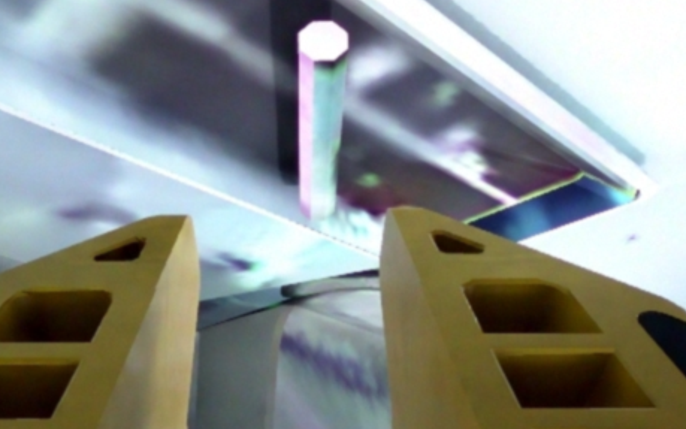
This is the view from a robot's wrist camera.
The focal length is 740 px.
lens-to-pale narrow stick seen at (317,195) distance - 15 centimeters.
depth reading for the point at (535,100) - 13 centimeters.
the point at (272,393) camera depth - 24 centimeters.
the point at (652,399) vs the point at (266,105) nearer camera - The point at (652,399).
distance between the point at (535,100) and the pale narrow stick seen at (317,195) - 5 centimeters.
lens-to-point at (47,308) distance - 8 centimeters.
